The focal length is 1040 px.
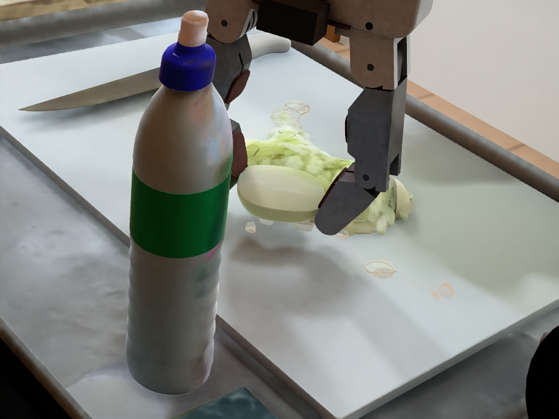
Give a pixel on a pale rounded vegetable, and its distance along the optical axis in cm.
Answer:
(270, 185), 77.8 cm

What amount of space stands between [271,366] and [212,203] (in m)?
0.146

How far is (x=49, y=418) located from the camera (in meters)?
0.592

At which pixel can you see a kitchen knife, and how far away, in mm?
(84, 95), 928 mm

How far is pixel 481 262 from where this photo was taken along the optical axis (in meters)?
0.801

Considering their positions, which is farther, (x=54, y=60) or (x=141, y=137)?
(x=54, y=60)

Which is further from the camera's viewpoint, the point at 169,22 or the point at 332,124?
the point at 169,22

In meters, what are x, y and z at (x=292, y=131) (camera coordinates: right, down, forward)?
(0.012, -0.069, 0.918)

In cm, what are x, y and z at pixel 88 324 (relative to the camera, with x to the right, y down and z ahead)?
(-12.6, 7.6, 69.1)

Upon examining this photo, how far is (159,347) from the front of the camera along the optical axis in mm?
619

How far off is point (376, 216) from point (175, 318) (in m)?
0.262

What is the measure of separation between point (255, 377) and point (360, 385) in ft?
0.222

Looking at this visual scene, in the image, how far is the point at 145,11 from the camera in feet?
3.756

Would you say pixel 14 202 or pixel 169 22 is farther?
pixel 169 22

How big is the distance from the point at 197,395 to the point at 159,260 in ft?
0.349

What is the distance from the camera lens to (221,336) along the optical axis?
69.9 centimetres

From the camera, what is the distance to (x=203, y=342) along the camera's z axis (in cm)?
62.7

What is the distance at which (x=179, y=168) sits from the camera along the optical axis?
55.6cm

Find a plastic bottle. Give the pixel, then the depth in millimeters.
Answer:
[171, 209], 569 millimeters

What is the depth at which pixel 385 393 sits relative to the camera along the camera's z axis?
2.158 feet

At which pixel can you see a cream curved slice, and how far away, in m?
(402, 207), 0.837 m
